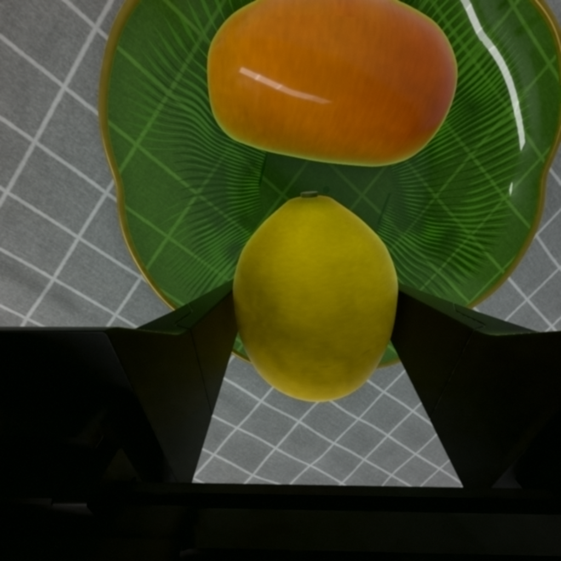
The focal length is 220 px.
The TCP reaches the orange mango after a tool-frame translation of 0.5 inches to the right, 3.1 inches up and 0.6 inches forward.
